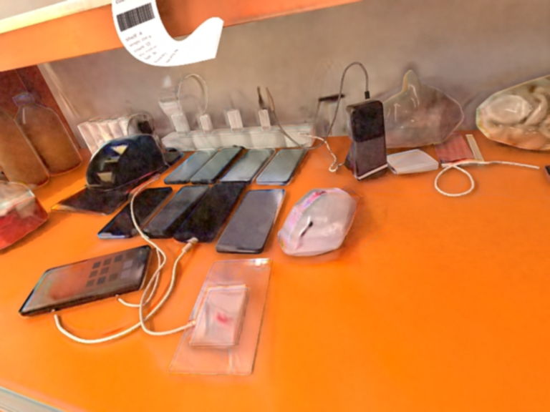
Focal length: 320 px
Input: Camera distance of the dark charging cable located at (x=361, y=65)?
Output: Roughly 505 mm.
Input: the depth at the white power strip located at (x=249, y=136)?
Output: Roughly 769 mm.
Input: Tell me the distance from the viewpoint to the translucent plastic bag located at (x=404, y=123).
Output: Roughly 590 mm.
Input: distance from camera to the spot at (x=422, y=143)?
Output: Roughly 616 mm.
